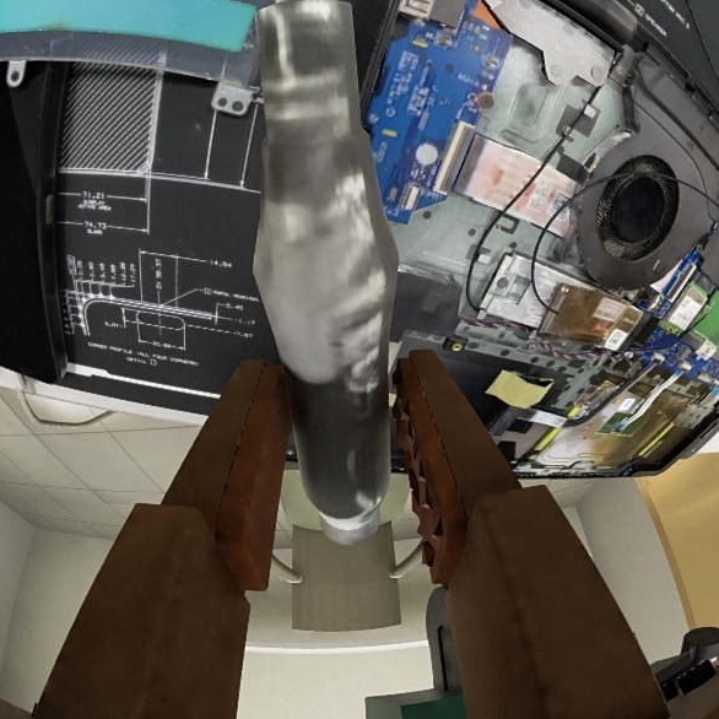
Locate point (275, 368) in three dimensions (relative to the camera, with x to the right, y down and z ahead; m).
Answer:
(-0.014, 0.001, 0.060)

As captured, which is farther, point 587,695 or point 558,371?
point 558,371

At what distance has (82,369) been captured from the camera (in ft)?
0.49

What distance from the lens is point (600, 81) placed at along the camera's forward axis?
0.07 metres

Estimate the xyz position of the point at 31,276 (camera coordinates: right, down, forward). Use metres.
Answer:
(-0.124, -0.032, 0.100)

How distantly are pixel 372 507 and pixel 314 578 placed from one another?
1.30 metres

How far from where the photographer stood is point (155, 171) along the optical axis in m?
0.10

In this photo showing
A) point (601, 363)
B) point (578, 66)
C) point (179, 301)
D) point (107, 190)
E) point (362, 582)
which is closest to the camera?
point (578, 66)

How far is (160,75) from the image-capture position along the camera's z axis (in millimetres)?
76

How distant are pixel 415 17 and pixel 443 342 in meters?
0.11

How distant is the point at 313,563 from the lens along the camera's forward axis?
3.870ft

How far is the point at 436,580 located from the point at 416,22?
4.37 inches

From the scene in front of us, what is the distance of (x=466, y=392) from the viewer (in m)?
0.17

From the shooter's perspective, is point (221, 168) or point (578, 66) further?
point (221, 168)

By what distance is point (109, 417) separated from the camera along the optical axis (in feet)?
4.65

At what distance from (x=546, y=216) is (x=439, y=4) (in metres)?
0.07

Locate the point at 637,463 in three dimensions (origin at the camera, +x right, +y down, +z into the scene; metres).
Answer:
(0.241, 0.087, 0.252)

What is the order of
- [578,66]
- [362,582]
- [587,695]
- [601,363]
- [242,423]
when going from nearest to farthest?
[587,695] < [242,423] < [578,66] < [601,363] < [362,582]

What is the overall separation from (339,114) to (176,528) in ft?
0.13

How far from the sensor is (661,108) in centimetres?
7.2

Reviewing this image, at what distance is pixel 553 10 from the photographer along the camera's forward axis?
0.198 feet

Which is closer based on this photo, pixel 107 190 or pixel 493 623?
pixel 493 623

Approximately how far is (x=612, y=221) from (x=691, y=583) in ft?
3.85
